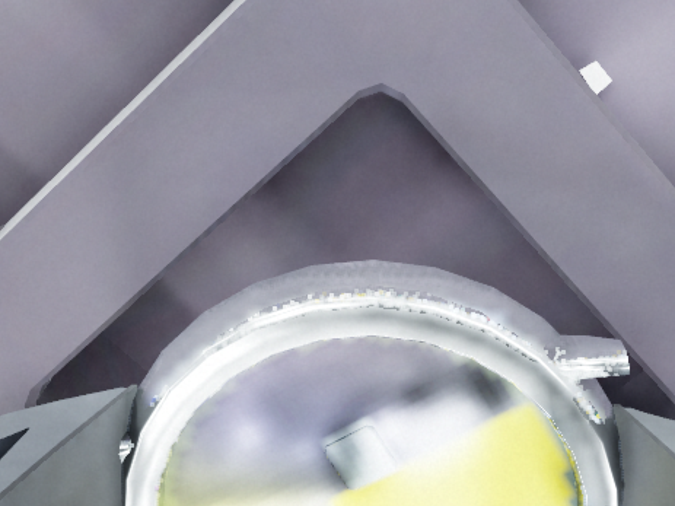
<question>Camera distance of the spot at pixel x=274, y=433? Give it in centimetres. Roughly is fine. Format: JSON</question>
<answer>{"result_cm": 11}</answer>
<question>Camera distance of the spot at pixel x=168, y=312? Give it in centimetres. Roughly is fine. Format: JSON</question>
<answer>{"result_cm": 16}</answer>
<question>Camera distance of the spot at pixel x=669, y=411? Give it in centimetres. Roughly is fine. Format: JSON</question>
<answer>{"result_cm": 15}</answer>
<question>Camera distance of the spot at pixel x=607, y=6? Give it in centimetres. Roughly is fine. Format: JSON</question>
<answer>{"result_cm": 14}</answer>
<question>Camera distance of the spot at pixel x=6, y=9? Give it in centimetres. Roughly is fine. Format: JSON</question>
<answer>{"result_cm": 14}</answer>
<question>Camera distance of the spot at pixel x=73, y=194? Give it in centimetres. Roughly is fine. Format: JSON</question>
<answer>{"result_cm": 12}</answer>
